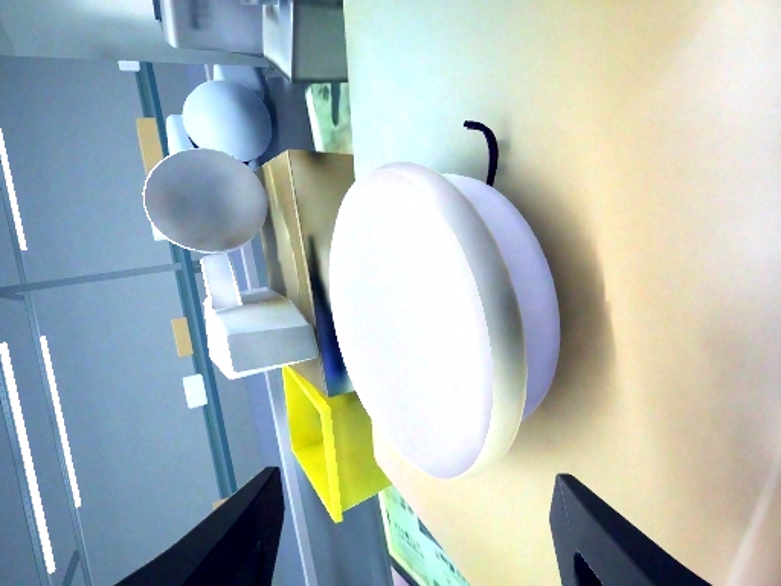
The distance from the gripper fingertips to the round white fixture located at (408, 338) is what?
approx. 61 millimetres
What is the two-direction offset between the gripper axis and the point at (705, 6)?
right by 60 millimetres, up by 99 millimetres
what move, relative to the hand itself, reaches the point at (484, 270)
right by 18 millimetres, up by 38 millimetres, forward by 41 millimetres
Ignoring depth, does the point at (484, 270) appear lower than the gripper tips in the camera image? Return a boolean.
false
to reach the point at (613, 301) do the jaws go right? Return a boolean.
true
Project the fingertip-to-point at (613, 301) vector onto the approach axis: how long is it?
approx. 44 millimetres
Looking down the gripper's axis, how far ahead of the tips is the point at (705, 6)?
approx. 39 millimetres
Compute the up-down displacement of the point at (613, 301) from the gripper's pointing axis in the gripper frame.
up by 28 millimetres
